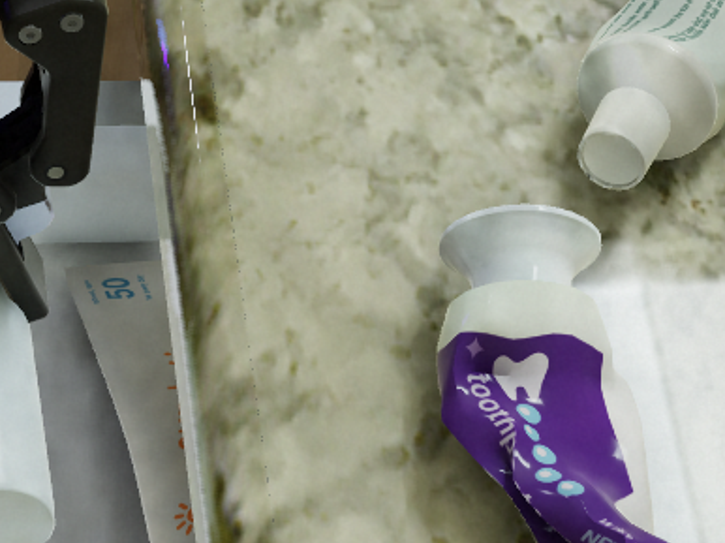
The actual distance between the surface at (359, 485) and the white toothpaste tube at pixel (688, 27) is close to 14.5 centimetres.
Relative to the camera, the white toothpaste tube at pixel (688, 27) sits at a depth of 69.4 centimetres.
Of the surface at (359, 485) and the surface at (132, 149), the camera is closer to the surface at (359, 485).
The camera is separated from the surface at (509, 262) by 64.5 centimetres.
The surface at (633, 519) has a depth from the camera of 62.1 centimetres.
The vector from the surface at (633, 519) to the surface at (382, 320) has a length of 8.4 centimetres.
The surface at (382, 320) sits 66.9 centimetres from the camera.
